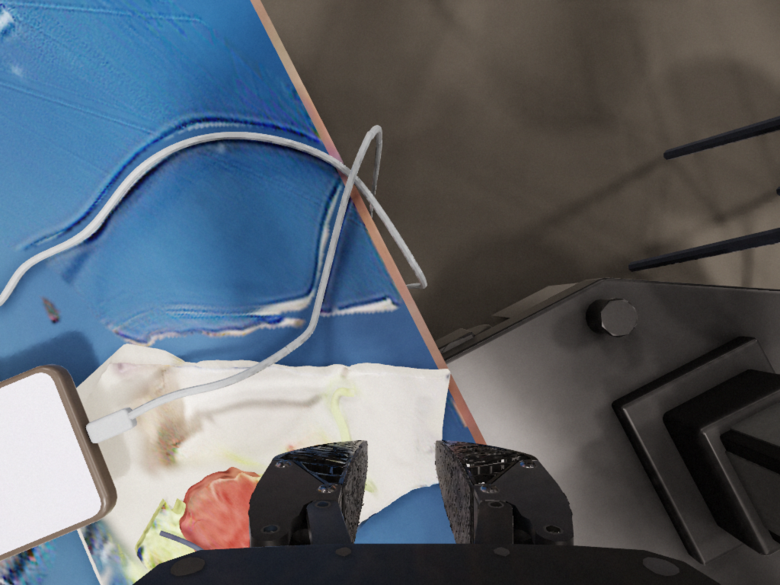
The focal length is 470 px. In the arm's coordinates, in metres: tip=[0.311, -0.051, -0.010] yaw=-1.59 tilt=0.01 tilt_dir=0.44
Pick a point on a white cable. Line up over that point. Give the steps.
White cable: at (127, 183)
Spot straight below the gripper: (399, 426)
Gap right in the picture ≈ -0.139 m
Gap up in the picture ≈ 0.123 m
Picture right, in the arm's axes = (cos(yaw), sin(yaw)) = (cos(-1.59), sin(-1.59)) = (-0.019, -1.000)
Picture up, in the arm's axes = (-sin(yaw), cos(yaw)) = (1.000, -0.019)
Move = gap right × picture right + gap up × picture up = -0.139 × (-0.019, -1.000) + 0.123 × (1.000, -0.019) = (0.126, 0.137) m
New position = tip + move = (0.311, -0.051) + (0.126, 0.137) = (0.437, 0.086) m
Length of the move = √(0.126² + 0.137²) = 0.186 m
Lined up before the move (within 0.02 m)? 0.186 ≥ 0.02, so no
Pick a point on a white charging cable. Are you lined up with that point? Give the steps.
White charging cable: at (353, 173)
Spot straight below the gripper: (399, 426)
Gap right in the picture ≈ -0.023 m
Gap up in the picture ≈ 0.128 m
Picture right, in the arm's axes = (cos(yaw), sin(yaw)) = (cos(-1.59), sin(-1.59)) = (-0.019, -1.000)
Picture up, in the arm's axes = (-sin(yaw), cos(yaw)) = (1.000, -0.019)
Move = gap right × picture right + gap up × picture up = -0.023 × (-0.019, -1.000) + 0.128 × (1.000, -0.019) = (0.128, 0.021) m
New position = tip + move = (0.311, -0.051) + (0.128, 0.021) = (0.439, -0.030) m
Length of the move = √(0.128² + 0.021²) = 0.130 m
Lined up (within 0.02 m)? 0.130 ≥ 0.02, so no
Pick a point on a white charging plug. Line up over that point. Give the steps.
White charging plug: at (102, 429)
Spot straight below the gripper: (399, 426)
Gap right in the picture ≈ -0.132 m
Gap up in the picture ≈ 0.006 m
Picture right, in the arm's axes = (cos(yaw), sin(yaw)) = (cos(-1.59), sin(-1.59)) = (-0.019, -1.000)
Picture up, in the arm's axes = (-sin(yaw), cos(yaw)) = (1.000, -0.019)
Move = gap right × picture right + gap up × picture up = -0.132 × (-0.019, -1.000) + 0.006 × (1.000, -0.019) = (0.009, 0.132) m
New position = tip + move = (0.311, -0.051) + (0.009, 0.132) = (0.320, 0.081) m
Length of the move = √(0.009² + 0.132²) = 0.132 m
Lined up before the move (within 0.02 m)? 0.132 ≥ 0.02, so no
